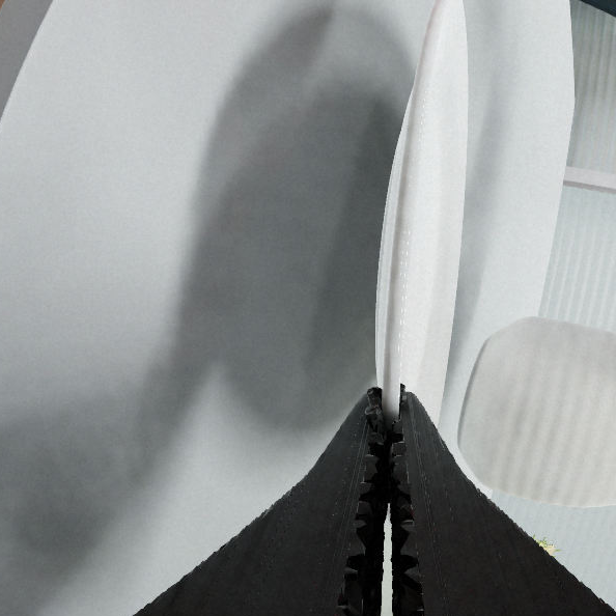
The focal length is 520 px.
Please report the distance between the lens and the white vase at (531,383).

0.226 metres.

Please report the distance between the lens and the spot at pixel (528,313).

0.765 metres.

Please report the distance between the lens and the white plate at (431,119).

0.142 metres.

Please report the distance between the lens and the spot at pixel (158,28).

0.084 metres.

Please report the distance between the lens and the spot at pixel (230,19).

0.098 metres.

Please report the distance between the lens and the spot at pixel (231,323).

0.128 metres.

